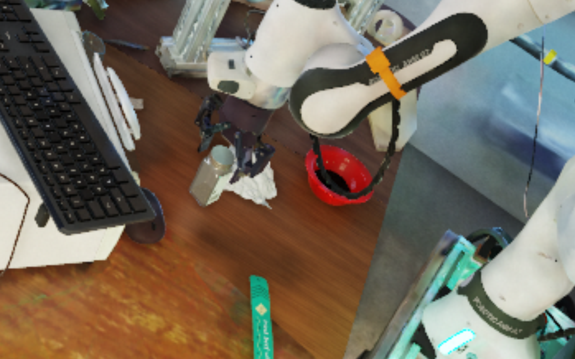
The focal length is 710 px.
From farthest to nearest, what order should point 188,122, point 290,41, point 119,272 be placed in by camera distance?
point 188,122, point 119,272, point 290,41

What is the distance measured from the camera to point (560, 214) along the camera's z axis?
1.048 metres

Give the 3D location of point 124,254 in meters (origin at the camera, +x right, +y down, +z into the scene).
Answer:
(-0.254, 0.117, 1.086)

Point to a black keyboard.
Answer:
[84, 173]

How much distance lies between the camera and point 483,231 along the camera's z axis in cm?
148.5

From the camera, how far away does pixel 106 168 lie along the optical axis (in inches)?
34.56

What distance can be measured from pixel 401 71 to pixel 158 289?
18.91 inches

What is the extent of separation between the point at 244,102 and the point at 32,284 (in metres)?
0.408

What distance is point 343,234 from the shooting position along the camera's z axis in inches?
53.10

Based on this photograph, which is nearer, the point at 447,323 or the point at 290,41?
the point at 290,41

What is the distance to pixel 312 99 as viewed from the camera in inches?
36.48

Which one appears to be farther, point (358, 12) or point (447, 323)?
point (358, 12)

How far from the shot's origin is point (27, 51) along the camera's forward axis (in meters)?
0.962

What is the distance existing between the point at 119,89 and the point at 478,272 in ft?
2.090

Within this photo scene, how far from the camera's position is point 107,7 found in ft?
4.711

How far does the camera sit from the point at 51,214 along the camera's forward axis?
0.787m

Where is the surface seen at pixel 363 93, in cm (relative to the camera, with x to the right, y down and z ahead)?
(9.3, -10.7, 91.7)

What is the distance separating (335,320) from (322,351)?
0.074m
